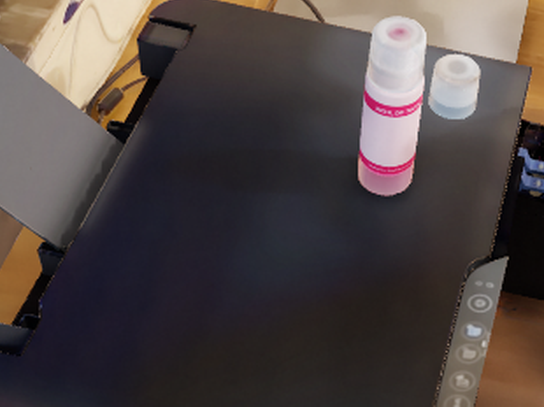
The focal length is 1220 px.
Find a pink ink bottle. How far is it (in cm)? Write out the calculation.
Pixel: (390, 171)
Edge pixels: (361, 132), (417, 137)
Apparent size = sqrt((417 - 361)^2 + (137 - 132)^2) = 56 px
Physical size: about 3.6 cm
Distance from the camera = focal length * physical size / apparent size = 1220 * 3.6 / 56 = 78.4 cm
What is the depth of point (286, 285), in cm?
76.9
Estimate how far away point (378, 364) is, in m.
0.735
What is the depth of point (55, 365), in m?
0.713
